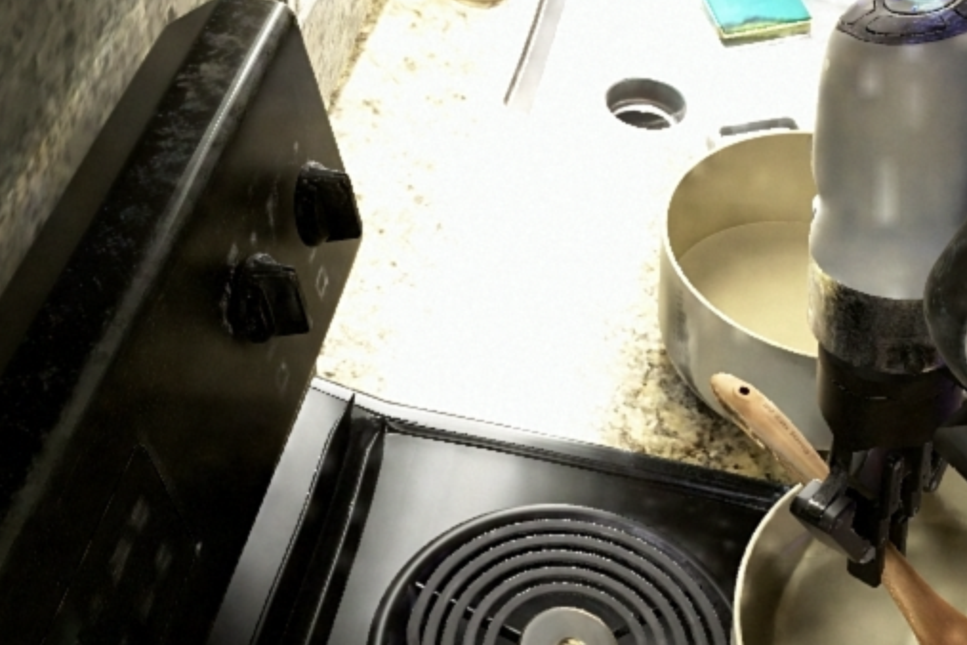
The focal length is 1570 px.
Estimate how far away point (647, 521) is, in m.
0.98
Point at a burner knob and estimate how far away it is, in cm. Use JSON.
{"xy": [273, 298], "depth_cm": 75.7}
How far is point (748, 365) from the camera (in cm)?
105.0
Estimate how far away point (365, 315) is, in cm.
114.9
